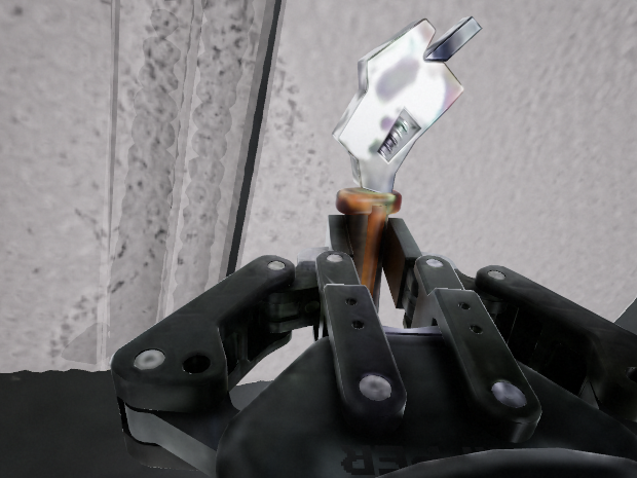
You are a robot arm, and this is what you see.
The camera depth at the spot at pixel column 375, row 351 is 8 centimeters.
The front-to-back separation from the spot at pixel column 374, row 387 back to the spot at pixel column 377, row 86 is 7 centimeters.
The distance from the camera to the spot at pixel column 53, row 467 is 22 centimeters.
Of the two, the spot at pixel column 258, row 314 and the spot at pixel column 343, row 393, the farther is the spot at pixel column 258, row 314.
Seen from the camera, the spot at pixel column 432, row 436 lies at a depth of 7 centimeters.
